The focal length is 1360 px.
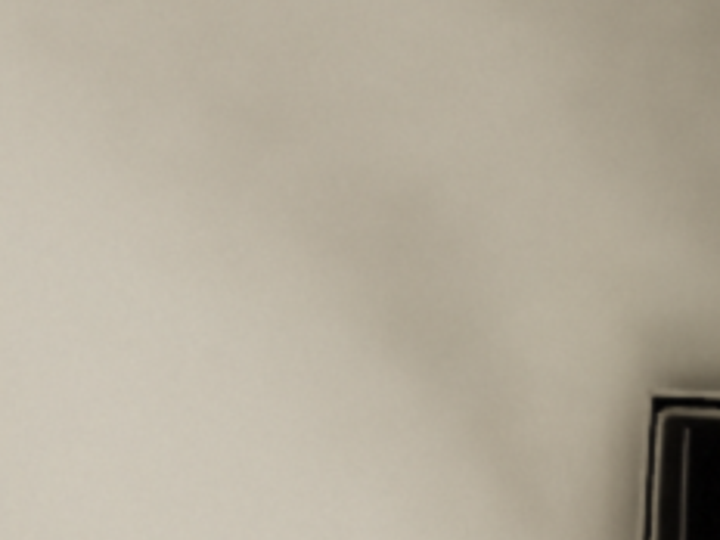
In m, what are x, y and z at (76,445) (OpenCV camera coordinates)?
(-0.043, 0.027, 0.214)

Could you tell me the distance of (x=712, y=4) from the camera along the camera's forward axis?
203 mm

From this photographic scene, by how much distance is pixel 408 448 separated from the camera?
20.9cm

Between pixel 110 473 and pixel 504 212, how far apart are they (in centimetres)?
7.2

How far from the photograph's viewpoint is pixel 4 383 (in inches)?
8.44

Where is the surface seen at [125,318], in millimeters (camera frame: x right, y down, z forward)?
(-35, 7, 212)

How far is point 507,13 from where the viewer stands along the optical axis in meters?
0.206

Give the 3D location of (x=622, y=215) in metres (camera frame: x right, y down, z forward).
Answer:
(0.040, -0.008, 0.205)

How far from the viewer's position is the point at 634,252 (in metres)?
0.205

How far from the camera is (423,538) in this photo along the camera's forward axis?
0.209 metres

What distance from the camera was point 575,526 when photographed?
0.207 metres

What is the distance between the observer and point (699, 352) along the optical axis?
204mm

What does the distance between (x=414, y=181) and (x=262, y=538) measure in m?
0.059

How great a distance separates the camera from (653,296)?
205mm
